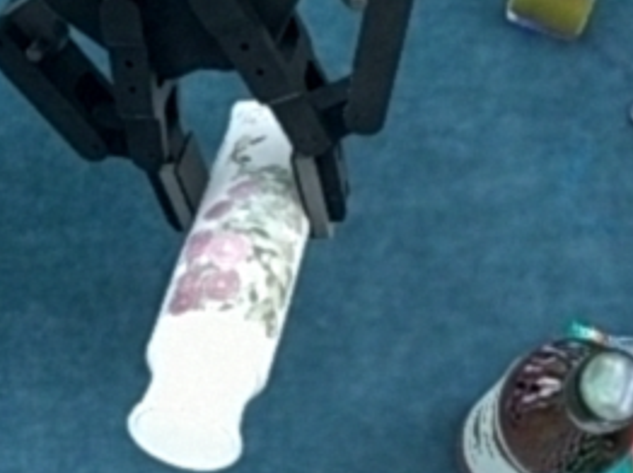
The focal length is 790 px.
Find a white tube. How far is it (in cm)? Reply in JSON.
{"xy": [223, 329], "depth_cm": 21.6}
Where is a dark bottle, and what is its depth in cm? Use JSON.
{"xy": [537, 452], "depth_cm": 30.7}
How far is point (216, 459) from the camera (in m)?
0.218
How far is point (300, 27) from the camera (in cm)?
23.0
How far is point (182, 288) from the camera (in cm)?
23.2
